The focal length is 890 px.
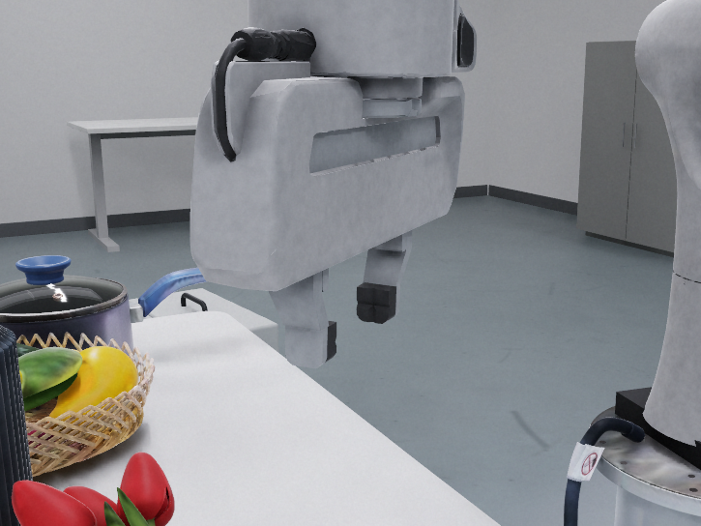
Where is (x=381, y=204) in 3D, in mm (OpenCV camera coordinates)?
(14, -26, 391)

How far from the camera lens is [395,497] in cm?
70.8

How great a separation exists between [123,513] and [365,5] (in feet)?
1.038

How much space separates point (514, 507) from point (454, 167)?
1.892m

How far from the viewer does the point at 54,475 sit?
2.486 feet

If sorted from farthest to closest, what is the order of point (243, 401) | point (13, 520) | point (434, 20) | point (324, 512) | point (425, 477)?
point (243, 401) > point (425, 477) > point (324, 512) > point (13, 520) > point (434, 20)

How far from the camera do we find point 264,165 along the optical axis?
30.5 cm

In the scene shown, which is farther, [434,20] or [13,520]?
[13,520]

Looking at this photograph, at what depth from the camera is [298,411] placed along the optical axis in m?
0.888

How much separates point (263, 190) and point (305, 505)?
448mm

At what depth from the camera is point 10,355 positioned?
52.2 centimetres

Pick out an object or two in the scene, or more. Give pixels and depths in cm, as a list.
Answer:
- cookware (59, 302): 94.2 cm
- wicker basket (125, 418): 80.1 cm

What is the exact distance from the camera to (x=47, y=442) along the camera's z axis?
721mm

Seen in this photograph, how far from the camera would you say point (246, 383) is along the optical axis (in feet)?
3.180

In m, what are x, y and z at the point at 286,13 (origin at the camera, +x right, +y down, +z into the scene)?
(-0.025, -0.097, 0.349)

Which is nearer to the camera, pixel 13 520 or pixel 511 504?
pixel 13 520

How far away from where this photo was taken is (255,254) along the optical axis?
12.20 inches

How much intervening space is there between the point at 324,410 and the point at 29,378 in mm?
286
